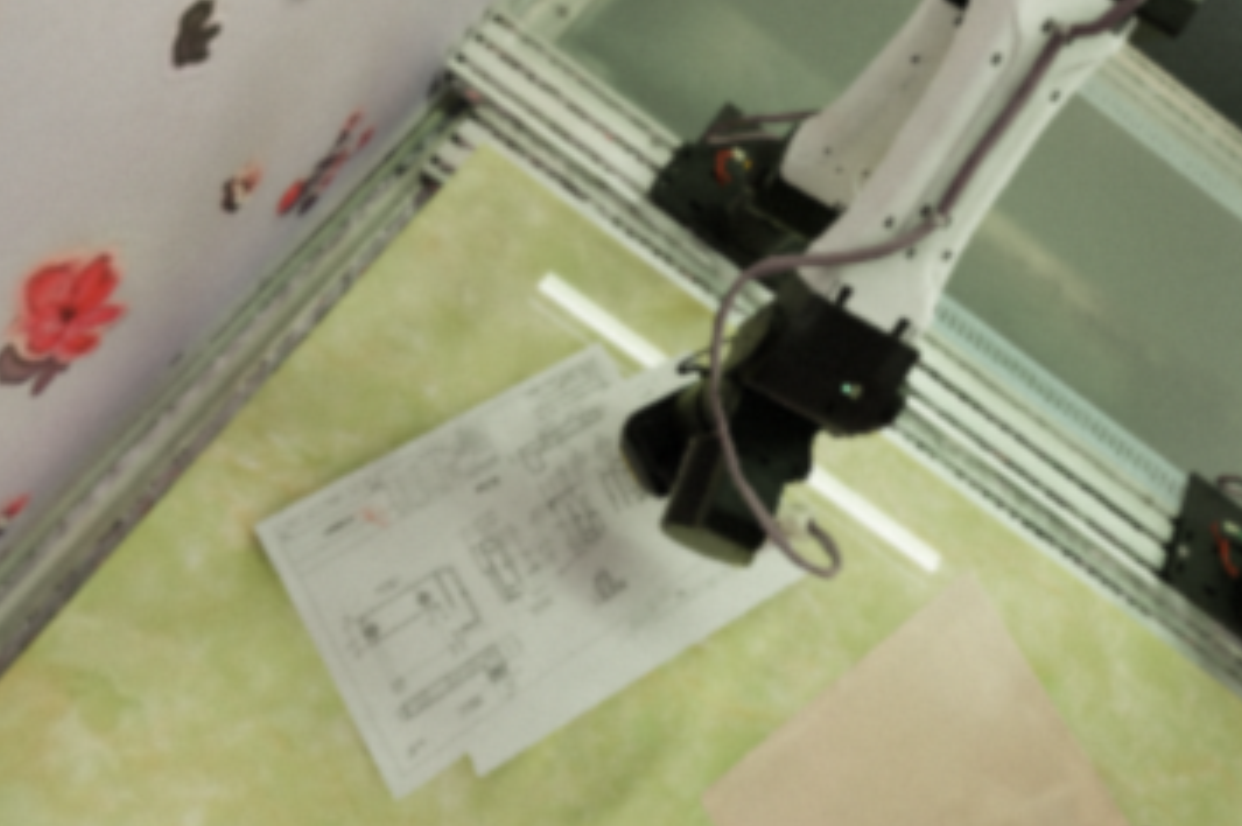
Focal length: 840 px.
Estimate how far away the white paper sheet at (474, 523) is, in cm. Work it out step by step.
Physical size ≈ 20.7 cm
Endpoints: (427, 434), (560, 682)
Size in pixels = √((560 - 427)² + (682 - 434)²) = 281 px
Distance from the camera = focal length · physical size / size in pixels = 840 · 20.7 / 281 = 61.9 cm
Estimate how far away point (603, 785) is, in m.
0.604
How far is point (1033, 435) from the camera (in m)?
0.820
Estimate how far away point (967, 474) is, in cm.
80.3
